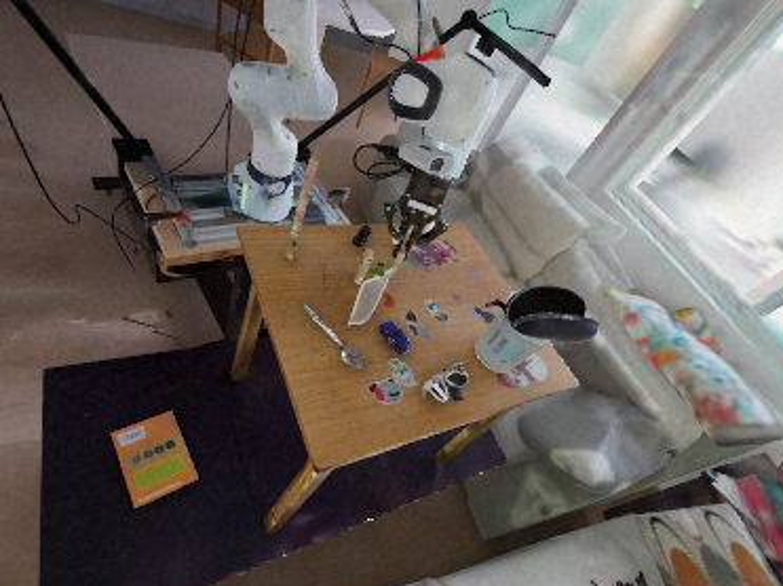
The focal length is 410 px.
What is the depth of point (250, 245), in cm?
79.1
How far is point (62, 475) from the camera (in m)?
0.91
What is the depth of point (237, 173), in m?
1.16
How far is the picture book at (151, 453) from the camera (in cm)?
102.8
